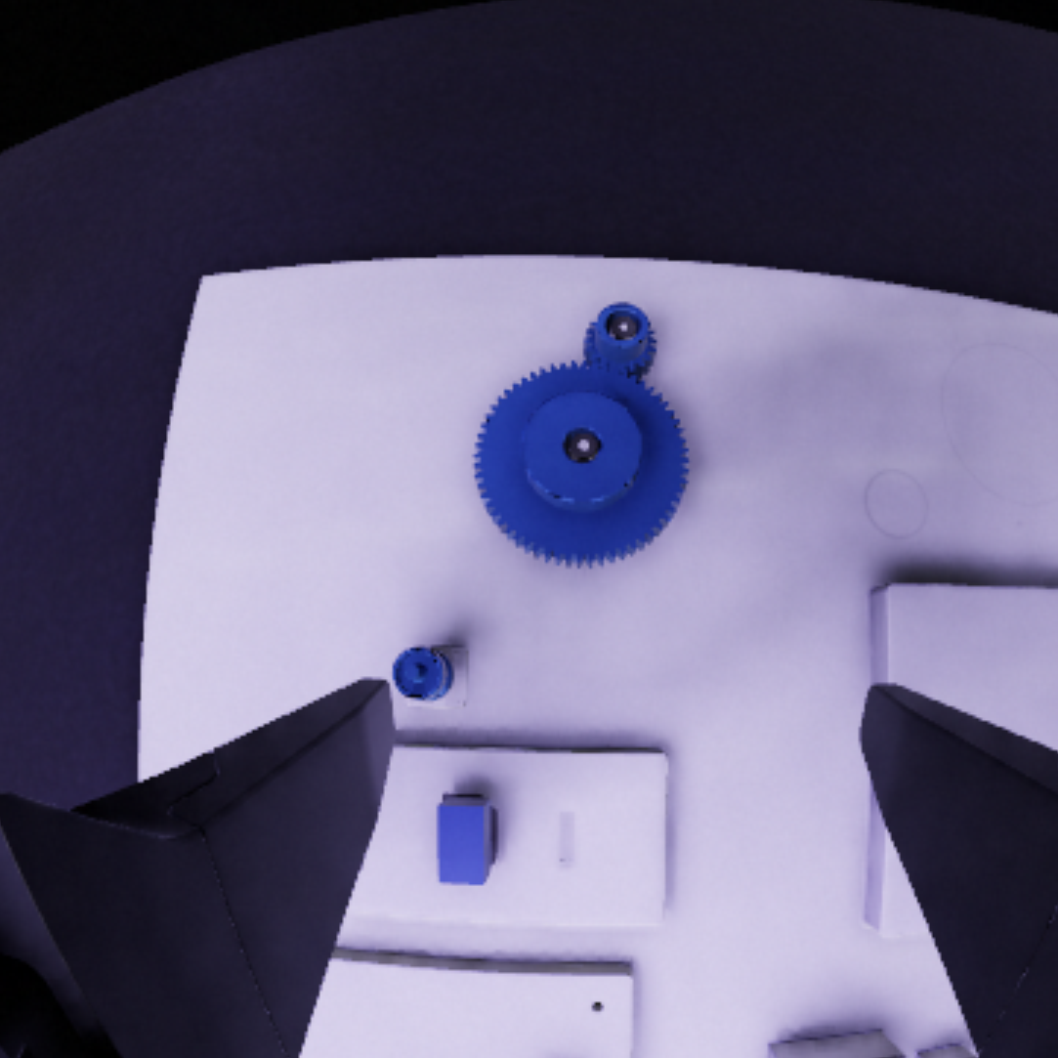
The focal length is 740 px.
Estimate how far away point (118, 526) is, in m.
0.219
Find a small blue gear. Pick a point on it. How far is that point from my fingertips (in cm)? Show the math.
Where the fingertips would meet: at (633, 718), depth ≈ 10.9 cm
Small blue gear: at (625, 350), depth ≈ 20.7 cm
Forward = object depth - fingertip depth = 20.7 - 10.9 = 9.8 cm
Right of the fingertips ≈ 0.2 cm
Down from the fingertips ≈ -9.0 cm
Total distance = sqrt(forward^2 + right^2 + down^2) = sqrt(9.8^2 + 0.2^2 + (-9.0)^2) = 13.3 cm
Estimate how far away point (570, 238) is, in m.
0.239
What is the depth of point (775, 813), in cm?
20.8
